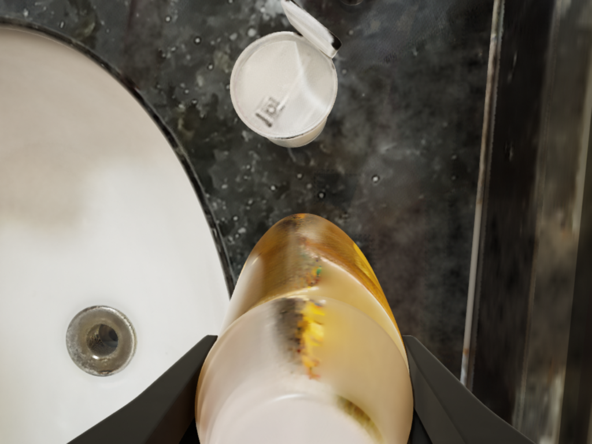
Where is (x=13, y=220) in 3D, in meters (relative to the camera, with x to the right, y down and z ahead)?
(-0.214, -0.001, 0.357)

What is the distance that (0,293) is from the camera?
37.1cm

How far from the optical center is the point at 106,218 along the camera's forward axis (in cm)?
36.7

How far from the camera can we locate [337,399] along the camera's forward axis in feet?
0.224

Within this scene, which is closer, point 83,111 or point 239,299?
point 239,299

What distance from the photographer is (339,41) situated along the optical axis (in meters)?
0.128

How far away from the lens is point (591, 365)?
0.156 meters

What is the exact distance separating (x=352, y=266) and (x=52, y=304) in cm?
34.8

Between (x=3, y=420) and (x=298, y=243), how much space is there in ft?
1.246

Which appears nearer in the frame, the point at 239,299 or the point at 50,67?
the point at 239,299

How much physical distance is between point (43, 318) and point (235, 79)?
0.318 metres

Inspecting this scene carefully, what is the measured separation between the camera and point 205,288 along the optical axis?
350 millimetres

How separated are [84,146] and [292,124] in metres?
0.231

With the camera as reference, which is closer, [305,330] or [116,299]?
[305,330]

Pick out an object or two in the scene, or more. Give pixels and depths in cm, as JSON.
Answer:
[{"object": "metal sink drain", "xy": [92, 332], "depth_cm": 39.6}, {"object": "small white container", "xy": [267, 81], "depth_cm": 16.0}]

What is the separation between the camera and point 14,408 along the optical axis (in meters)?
0.380

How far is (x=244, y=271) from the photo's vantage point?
4.98 inches

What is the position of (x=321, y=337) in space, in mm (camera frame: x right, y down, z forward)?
(4, 20, 80)
